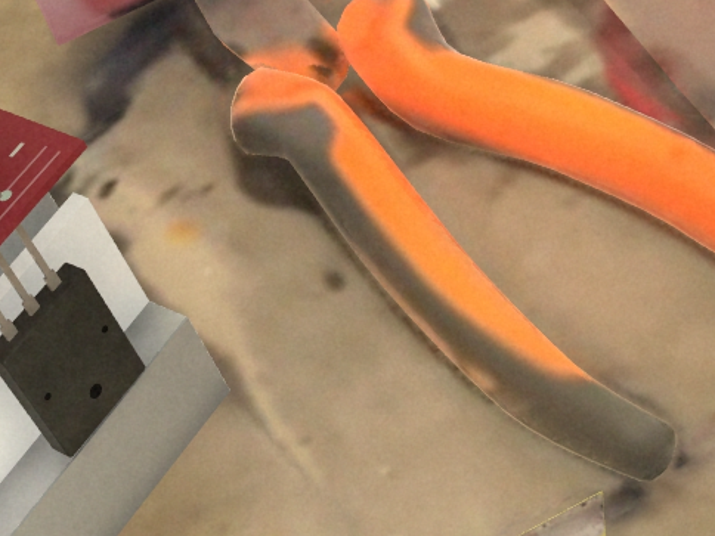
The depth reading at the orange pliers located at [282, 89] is 36.6 cm.
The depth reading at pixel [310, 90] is 36.5 cm.
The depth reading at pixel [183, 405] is 33.7 cm.
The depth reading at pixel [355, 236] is 34.3 cm.
